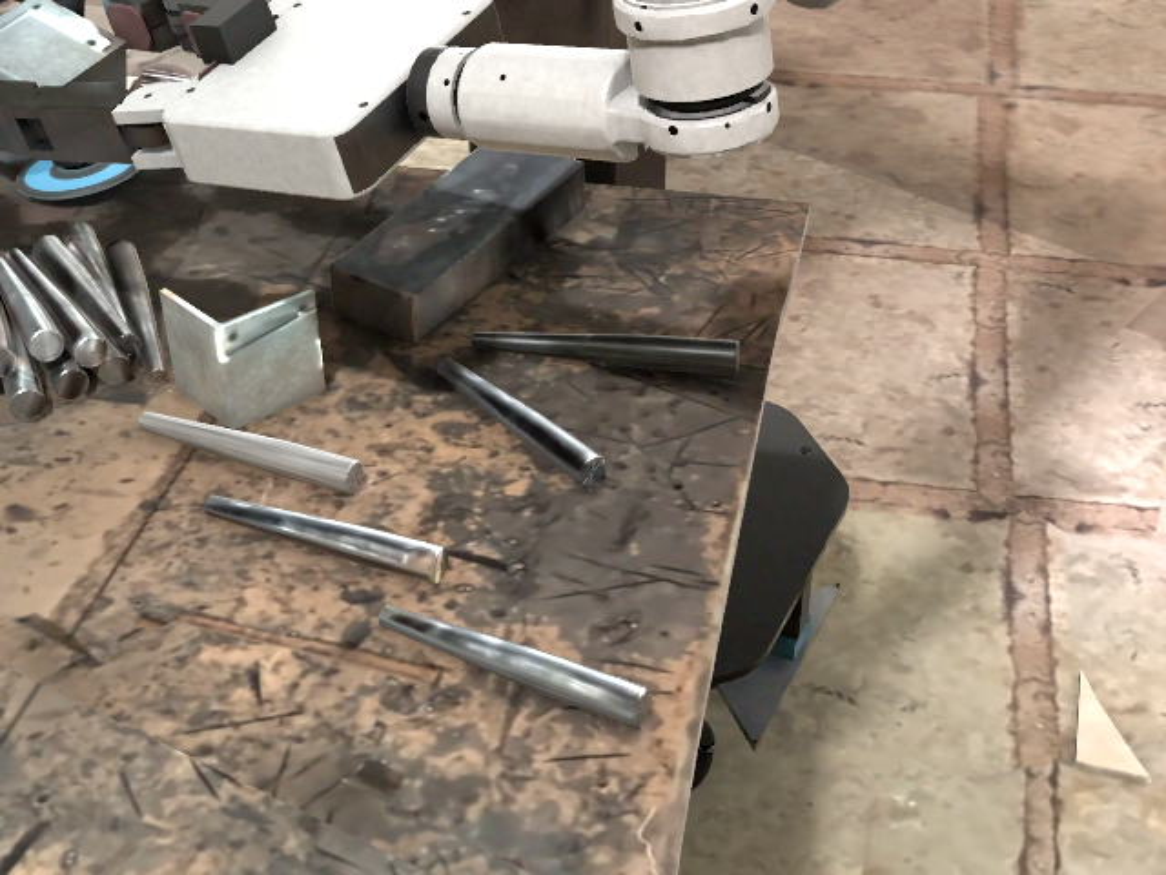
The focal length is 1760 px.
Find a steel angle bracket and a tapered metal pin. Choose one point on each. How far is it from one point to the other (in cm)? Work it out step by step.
Steel angle bracket: pixel (259, 385), depth ≈ 107.8 cm
Tapered metal pin: pixel (645, 350), depth ≈ 111.8 cm
Gap across the image ≈ 23.9 cm
Depth gap = 111.8 − 107.8 = 4.0 cm
Distance = √(gap across the image² + depth gap²) = √(23.9² + 4.0²) = 24.2 cm
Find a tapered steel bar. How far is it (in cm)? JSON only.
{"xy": [634, 708], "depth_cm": 86.6}
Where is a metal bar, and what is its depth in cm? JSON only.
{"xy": [55, 263], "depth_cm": 118.8}
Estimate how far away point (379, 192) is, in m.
1.32
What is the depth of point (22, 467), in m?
1.05
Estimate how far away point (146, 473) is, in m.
1.05
